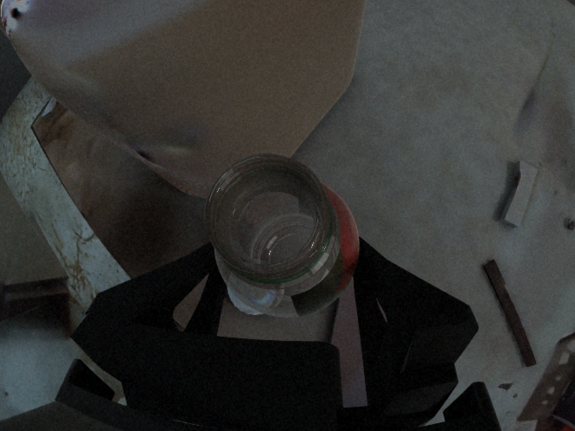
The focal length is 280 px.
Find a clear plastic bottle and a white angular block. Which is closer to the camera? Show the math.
Clear plastic bottle: at (265, 261), depth ≈ 23.6 cm
White angular block: at (520, 195), depth ≈ 29.2 cm
Depths: 23.6 < 29.2
Closer: clear plastic bottle
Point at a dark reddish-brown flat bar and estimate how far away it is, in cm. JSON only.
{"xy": [498, 286], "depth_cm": 27.2}
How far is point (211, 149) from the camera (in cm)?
18.6
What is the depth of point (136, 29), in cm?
8.1
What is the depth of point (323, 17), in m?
0.172
